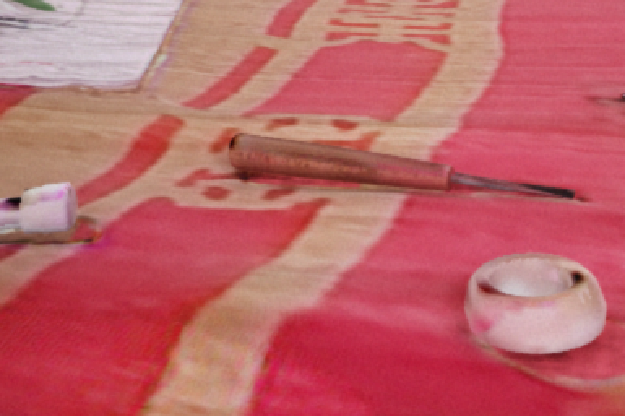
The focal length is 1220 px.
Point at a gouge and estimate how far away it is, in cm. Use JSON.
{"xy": [281, 155], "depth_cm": 57.5}
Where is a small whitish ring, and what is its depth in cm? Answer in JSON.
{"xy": [513, 306], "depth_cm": 41.8}
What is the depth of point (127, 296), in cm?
46.8
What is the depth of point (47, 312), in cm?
45.7
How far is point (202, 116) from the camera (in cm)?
65.9
